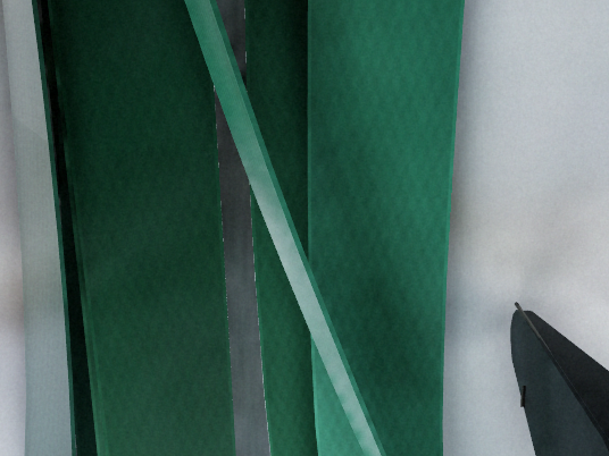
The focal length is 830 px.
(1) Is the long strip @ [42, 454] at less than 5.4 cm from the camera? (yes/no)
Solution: No.
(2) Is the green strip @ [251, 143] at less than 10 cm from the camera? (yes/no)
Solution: Yes.
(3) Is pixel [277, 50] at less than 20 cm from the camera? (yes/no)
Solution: Yes.
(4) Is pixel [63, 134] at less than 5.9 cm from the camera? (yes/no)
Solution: No.
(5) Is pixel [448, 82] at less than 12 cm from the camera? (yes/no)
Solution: Yes.
